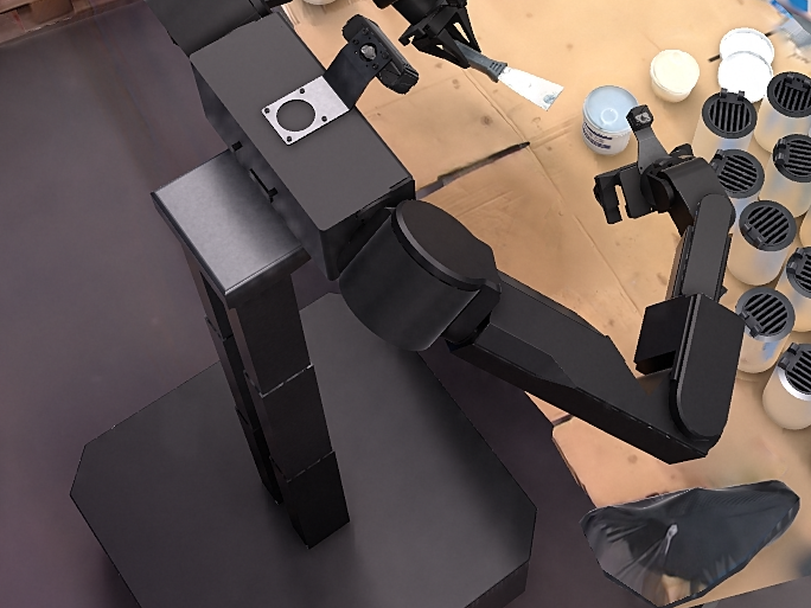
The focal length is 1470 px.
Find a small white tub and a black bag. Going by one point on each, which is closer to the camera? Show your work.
Small white tub: at (679, 69), depth ≈ 228.6 cm
Black bag: at (697, 549), depth ≈ 186.7 cm
Depths: 186.7 < 228.6
Closer to the camera: black bag
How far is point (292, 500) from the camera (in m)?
2.194
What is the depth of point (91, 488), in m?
2.429
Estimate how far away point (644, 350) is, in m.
1.710
